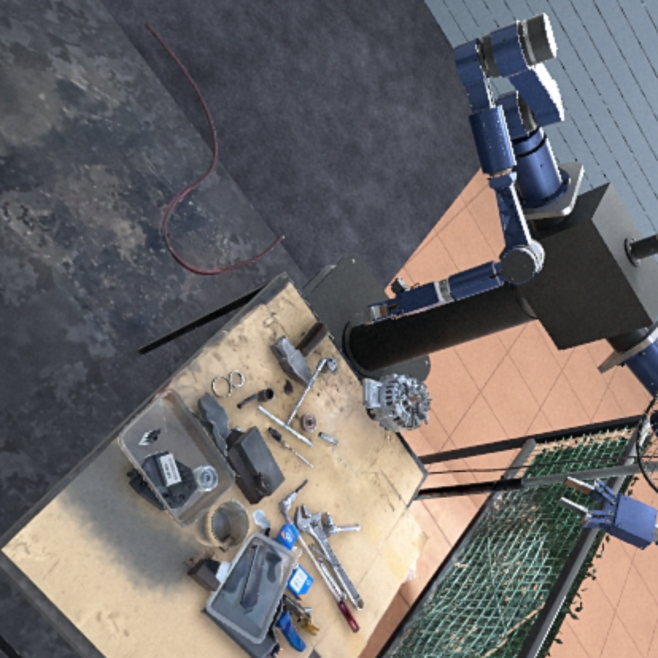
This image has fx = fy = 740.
Q1. If you stretched a string from the translucent grey container near (234, 525) straight to the point at (153, 593), how long would it be?
A1. Around 0.2 metres.

Q2. Roughly how far is the dark rectangular block near (251, 456) from the point at (522, 507) in the actual scene?
A2. It's about 0.8 metres.

Q3. depth from camera for the long handled ratchet near (347, 611)
A3. Roughly 1.5 metres.

Q4. Next, the distance between the long handled ratchet near (347, 611) and the plastic tub near (166, 409).
A4. My estimate is 0.6 metres.

